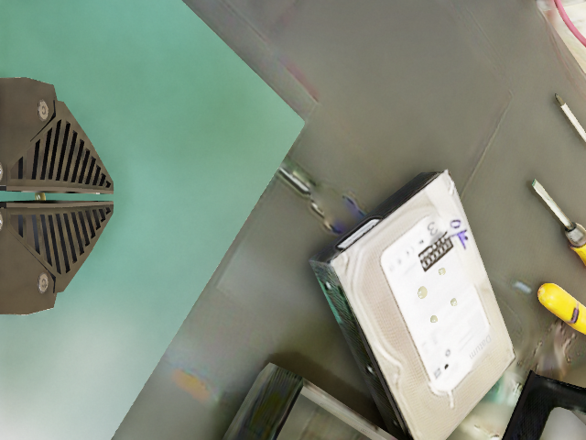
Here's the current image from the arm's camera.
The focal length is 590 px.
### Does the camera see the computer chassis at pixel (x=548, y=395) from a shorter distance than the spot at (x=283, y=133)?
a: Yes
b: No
b: No

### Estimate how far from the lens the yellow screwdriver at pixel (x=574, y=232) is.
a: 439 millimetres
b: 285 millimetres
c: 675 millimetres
a: 439 millimetres

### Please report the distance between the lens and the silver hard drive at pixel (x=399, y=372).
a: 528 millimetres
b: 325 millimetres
b: 325 millimetres

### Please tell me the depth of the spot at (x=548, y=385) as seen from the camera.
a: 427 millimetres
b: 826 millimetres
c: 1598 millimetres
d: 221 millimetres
a: 427 millimetres

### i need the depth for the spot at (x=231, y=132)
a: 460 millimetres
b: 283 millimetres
b: 283 millimetres

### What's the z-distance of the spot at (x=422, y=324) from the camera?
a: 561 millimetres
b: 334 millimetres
b: 334 millimetres

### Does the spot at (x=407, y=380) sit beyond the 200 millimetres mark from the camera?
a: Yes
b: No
a: Yes

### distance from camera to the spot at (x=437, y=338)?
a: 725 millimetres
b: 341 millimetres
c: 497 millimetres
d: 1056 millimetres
b: 341 millimetres

